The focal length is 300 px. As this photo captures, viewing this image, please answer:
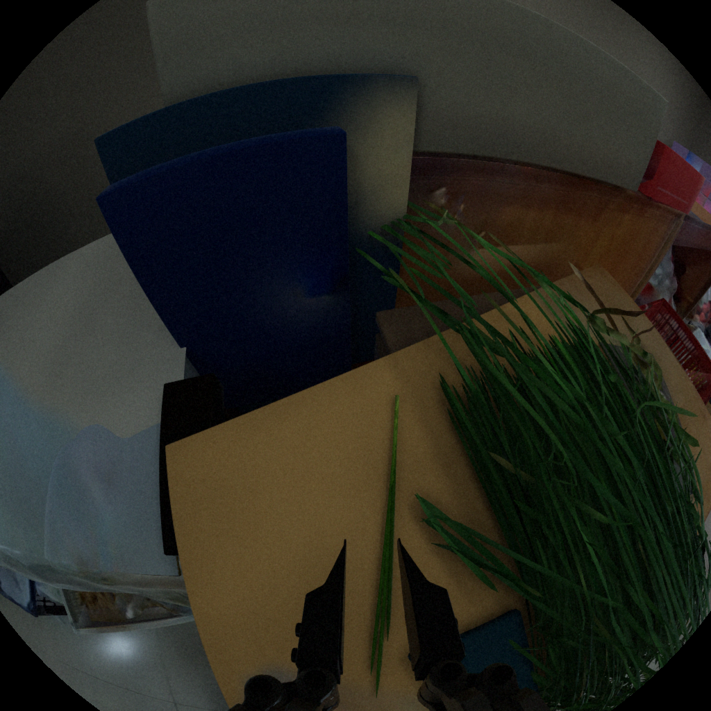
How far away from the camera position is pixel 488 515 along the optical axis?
188 mm

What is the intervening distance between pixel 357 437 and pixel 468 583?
0.465 feet

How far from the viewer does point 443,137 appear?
25.9cm

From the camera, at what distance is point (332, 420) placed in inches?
9.33

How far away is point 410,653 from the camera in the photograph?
61 millimetres

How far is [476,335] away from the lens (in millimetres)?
221

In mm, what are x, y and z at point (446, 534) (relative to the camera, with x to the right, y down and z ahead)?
(62, 121, 172)

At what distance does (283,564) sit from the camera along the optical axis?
17.0 cm

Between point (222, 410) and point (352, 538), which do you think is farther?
point (222, 410)

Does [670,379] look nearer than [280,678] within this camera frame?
No

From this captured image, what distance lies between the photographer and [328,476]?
0.689ft

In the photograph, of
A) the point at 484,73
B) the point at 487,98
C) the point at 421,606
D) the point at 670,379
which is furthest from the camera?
the point at 670,379

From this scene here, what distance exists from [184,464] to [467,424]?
0.743ft

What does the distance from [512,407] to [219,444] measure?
0.740 ft

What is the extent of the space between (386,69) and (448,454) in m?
0.35

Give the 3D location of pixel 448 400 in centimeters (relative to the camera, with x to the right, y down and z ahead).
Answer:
(7.5, 3.7, 23.6)

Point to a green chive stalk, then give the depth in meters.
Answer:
[387, 571], 0.167 meters

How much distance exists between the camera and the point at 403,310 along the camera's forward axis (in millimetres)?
344
